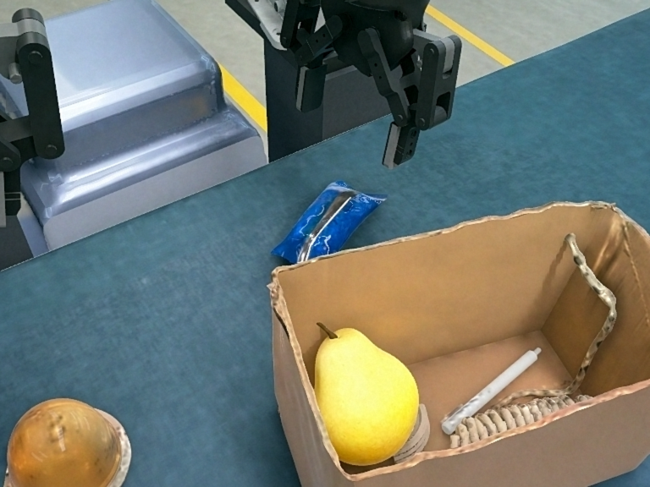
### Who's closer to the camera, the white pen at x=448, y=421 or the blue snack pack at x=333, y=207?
The white pen.

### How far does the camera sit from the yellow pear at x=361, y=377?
46.5 cm.

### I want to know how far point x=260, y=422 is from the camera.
53.0 cm.

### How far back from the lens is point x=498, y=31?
230.1 cm.

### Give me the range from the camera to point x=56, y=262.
62.9 cm.

